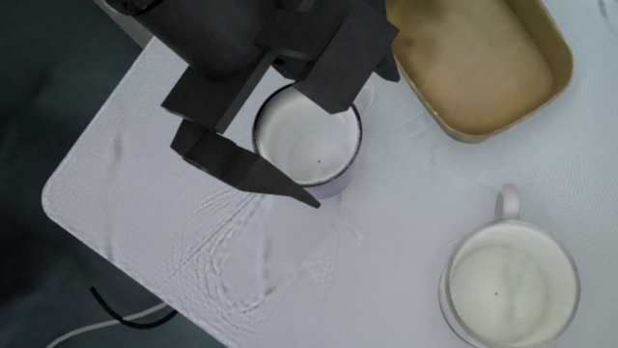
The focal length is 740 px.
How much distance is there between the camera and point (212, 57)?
364 mm

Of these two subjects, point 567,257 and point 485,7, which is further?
point 485,7

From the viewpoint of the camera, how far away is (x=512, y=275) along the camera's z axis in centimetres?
55.8

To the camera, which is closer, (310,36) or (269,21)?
(310,36)

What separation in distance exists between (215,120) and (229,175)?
0.112 ft

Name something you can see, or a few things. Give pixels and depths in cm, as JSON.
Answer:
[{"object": "white mug", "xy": [496, 300], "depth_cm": 55.6}]

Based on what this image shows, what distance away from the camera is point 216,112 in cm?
36.4

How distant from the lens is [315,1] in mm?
373

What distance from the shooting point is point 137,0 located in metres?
0.34

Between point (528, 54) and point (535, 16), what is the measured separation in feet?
0.11

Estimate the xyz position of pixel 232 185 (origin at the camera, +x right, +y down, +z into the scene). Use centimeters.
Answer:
(-3.9, 0.6, 37.5)

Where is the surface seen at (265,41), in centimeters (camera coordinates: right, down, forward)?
(-2.0, -6.1, 33.9)

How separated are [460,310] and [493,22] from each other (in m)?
0.24

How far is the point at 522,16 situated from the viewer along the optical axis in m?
0.60

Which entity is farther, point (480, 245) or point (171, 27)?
point (480, 245)

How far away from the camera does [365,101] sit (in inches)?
22.65

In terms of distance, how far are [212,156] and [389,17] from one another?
0.956 feet

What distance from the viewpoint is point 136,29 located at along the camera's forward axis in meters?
1.29
